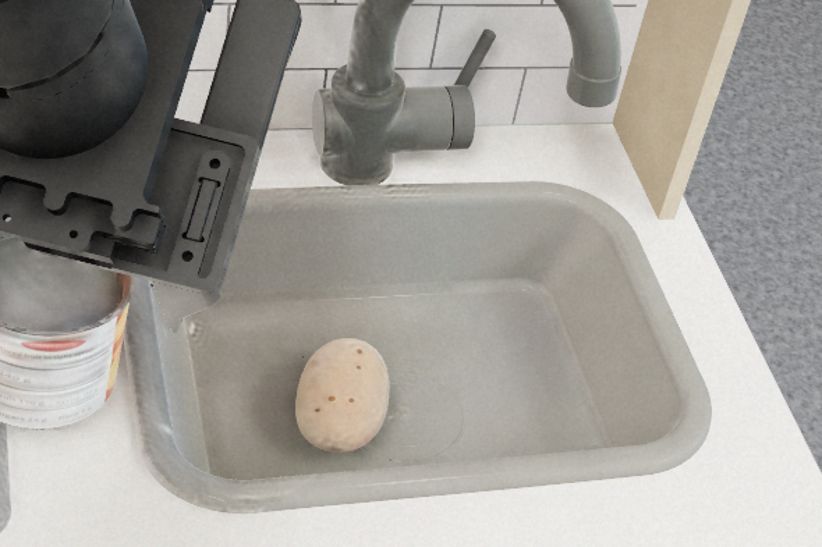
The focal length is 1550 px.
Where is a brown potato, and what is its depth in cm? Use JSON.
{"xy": [339, 391], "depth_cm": 67.0}
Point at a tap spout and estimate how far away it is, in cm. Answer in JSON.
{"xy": [379, 11], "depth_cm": 67.2}
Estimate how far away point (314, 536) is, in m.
0.59
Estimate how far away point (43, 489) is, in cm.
58.4
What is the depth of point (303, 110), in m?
0.75
